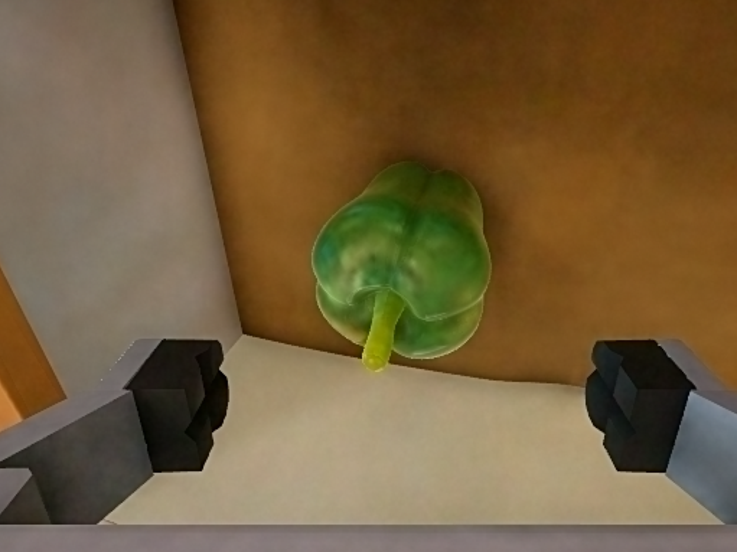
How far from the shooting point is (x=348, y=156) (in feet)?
0.520

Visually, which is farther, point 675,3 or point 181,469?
point 675,3

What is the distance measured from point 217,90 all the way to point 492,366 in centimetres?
13.7

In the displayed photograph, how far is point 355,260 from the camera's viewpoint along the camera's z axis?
12.2cm

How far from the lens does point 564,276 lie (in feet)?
0.542

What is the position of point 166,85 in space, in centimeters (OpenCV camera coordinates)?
(-6.1, -5.7, 15.3)

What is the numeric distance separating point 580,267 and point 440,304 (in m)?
0.067

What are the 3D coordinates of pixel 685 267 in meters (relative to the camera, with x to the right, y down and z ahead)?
(0.099, -0.003, 0.153)

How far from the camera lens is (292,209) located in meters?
0.176

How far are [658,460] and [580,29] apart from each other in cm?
10.1

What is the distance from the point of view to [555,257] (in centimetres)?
16.1

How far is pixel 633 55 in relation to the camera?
12.5cm

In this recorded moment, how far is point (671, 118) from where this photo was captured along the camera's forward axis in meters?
0.131

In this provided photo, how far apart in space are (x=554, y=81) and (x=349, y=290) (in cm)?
7.8

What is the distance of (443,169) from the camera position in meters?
0.152

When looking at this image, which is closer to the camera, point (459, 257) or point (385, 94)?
point (459, 257)

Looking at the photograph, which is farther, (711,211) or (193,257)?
(193,257)

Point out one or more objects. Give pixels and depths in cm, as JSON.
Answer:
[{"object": "green bell pepper", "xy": [385, 261], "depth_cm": 12.1}]
